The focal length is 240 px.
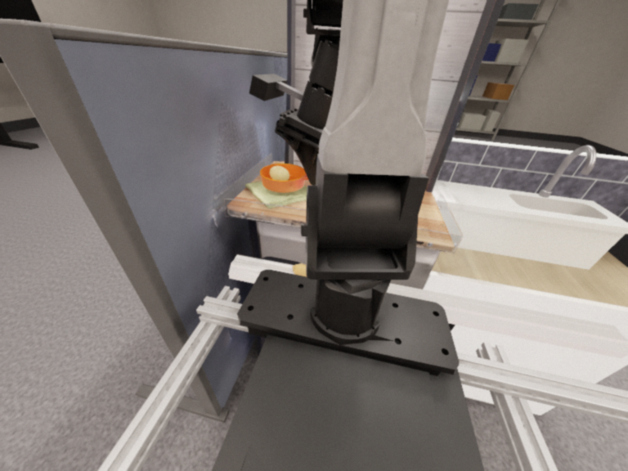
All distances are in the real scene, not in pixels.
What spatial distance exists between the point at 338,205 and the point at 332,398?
0.16 metres

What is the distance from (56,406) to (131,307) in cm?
33.6

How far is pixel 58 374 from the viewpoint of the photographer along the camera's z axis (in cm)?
73.5

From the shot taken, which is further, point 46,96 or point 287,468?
point 46,96

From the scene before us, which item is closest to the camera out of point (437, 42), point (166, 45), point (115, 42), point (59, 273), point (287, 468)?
point (437, 42)

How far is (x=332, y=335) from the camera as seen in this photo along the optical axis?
0.20 meters

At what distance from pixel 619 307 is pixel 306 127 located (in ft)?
2.18

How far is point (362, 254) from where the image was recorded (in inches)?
7.92

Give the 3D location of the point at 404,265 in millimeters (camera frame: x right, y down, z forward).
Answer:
(69, 23, 183)

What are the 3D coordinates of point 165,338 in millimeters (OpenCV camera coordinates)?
(-273, 188, 438)

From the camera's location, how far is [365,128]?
0.14 metres

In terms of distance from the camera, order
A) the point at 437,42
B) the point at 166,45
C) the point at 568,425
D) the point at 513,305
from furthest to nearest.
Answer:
the point at 568,425, the point at 513,305, the point at 166,45, the point at 437,42

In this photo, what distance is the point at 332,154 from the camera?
14.3 cm

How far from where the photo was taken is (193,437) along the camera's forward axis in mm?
632

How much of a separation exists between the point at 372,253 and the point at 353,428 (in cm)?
13.3

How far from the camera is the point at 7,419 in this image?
641 mm

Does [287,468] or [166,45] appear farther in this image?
[166,45]

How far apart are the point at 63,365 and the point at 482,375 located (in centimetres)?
112.6

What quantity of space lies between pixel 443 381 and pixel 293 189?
0.36 metres

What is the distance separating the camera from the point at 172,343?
44.6 cm

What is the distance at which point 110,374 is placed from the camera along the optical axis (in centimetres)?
74.1

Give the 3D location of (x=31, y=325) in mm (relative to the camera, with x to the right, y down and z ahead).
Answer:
(-1011, 323, 854)

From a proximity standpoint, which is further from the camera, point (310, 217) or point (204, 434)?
point (204, 434)
